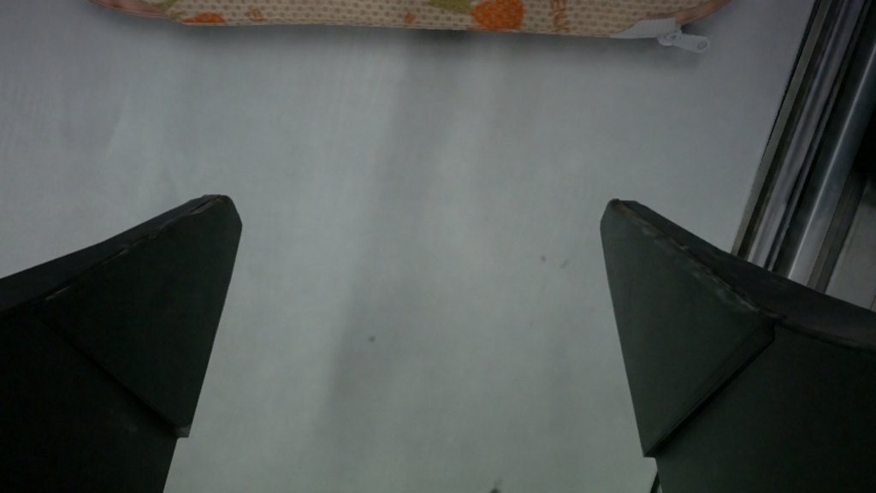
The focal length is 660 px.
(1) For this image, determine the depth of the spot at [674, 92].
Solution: 28.4 centimeters from the camera.
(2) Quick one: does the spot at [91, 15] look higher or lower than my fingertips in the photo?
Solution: In the photo, the spot at [91, 15] appears higher than the fingertips.
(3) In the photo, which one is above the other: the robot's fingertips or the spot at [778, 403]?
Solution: In the photo, the robot's fingertips are above the spot at [778, 403].
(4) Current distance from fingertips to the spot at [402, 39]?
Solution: Estimated at 16.1 centimeters.
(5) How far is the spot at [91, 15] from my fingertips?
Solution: Approximately 22.4 centimeters.
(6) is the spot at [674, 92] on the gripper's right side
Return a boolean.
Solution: True
